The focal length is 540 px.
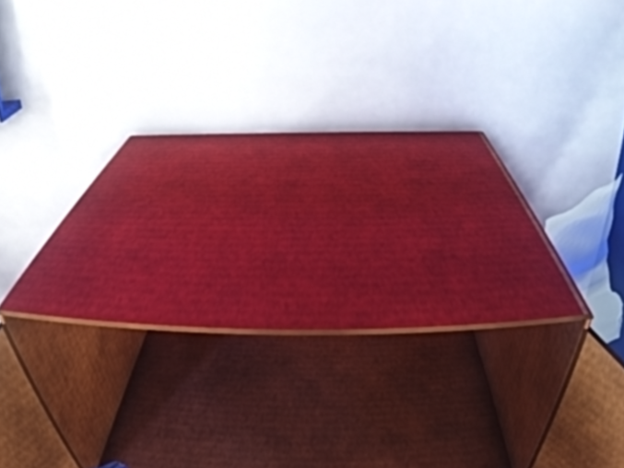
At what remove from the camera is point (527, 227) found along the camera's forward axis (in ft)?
0.704

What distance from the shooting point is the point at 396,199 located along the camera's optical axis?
239 mm

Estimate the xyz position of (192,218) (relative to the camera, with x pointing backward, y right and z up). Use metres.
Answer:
(-0.230, -0.052, 0.006)

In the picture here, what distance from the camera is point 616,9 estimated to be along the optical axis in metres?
0.257

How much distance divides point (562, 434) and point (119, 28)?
30.3cm

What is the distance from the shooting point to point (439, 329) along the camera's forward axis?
6.70 inches

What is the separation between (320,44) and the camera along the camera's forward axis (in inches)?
11.00

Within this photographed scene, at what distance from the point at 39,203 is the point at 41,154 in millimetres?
39

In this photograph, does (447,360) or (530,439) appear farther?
(447,360)

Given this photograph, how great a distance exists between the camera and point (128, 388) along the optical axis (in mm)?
302

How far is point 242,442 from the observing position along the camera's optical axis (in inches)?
10.68

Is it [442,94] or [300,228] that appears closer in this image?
[300,228]

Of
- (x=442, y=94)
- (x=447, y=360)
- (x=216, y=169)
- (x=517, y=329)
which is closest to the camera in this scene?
(x=517, y=329)

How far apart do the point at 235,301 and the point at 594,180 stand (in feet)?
0.848

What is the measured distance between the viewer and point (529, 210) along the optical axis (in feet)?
0.740

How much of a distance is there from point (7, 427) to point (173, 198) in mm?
129

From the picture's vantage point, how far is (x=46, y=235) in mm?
360

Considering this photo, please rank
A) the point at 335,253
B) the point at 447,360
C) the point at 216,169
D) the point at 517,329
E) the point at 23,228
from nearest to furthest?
the point at 335,253, the point at 517,329, the point at 216,169, the point at 447,360, the point at 23,228

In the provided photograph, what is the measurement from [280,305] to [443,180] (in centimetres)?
11.4

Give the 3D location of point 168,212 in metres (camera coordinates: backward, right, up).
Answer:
(-0.235, -0.064, 0.009)

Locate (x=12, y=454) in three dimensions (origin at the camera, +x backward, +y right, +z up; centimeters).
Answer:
(-19.4, -12.8, -9.9)

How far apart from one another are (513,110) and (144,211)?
214mm

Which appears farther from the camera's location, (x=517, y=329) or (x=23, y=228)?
(x=23, y=228)
